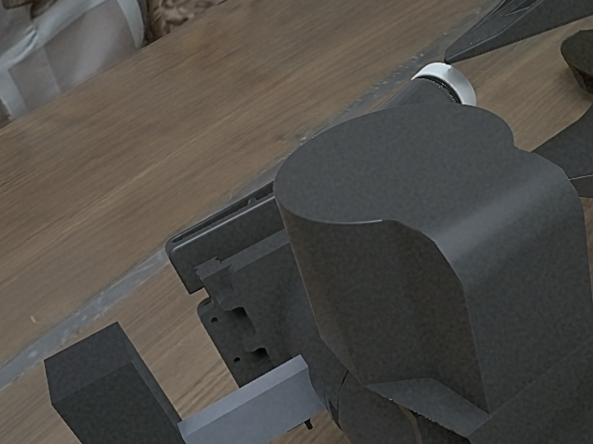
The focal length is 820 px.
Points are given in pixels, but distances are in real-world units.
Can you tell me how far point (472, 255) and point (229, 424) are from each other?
0.451 ft

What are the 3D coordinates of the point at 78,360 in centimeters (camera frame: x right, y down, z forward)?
(-6.6, 4.3, 25.6)

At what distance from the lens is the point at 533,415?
0.178 meters

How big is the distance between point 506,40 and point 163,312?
13.02 inches

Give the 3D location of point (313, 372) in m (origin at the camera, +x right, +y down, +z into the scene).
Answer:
(0.006, 0.049, 0.265)

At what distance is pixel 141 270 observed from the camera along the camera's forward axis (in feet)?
2.080

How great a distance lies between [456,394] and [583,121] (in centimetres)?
30.6

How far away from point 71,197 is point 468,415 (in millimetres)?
589

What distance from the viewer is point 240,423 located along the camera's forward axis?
10.57 inches

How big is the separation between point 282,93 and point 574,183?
42.7 centimetres

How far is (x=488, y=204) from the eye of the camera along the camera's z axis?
16.2 centimetres

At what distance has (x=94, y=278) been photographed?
0.635m

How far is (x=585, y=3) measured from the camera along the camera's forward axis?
0.354 meters

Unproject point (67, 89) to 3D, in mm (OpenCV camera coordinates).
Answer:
(-225, -131, 853)

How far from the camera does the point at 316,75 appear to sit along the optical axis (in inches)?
31.84

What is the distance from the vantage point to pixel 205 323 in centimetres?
29.2

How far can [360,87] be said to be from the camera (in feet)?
2.569
